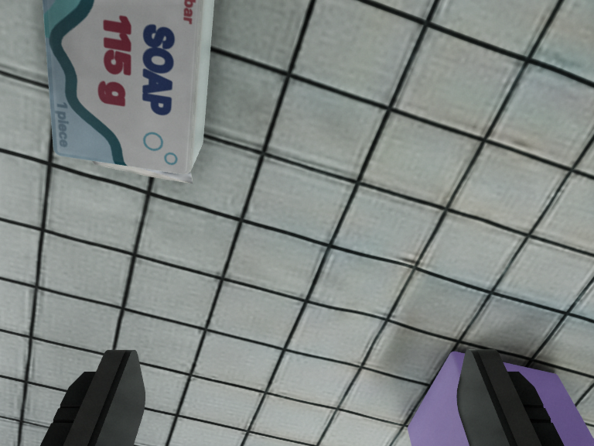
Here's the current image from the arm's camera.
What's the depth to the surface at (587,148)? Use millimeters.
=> 238 millimeters.
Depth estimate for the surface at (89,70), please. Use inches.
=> About 7.4 inches.
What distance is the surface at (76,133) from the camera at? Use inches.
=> Close to 7.8 inches.
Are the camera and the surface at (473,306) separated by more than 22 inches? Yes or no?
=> no
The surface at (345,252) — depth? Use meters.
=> Around 0.267 meters.
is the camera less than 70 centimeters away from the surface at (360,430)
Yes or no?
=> yes
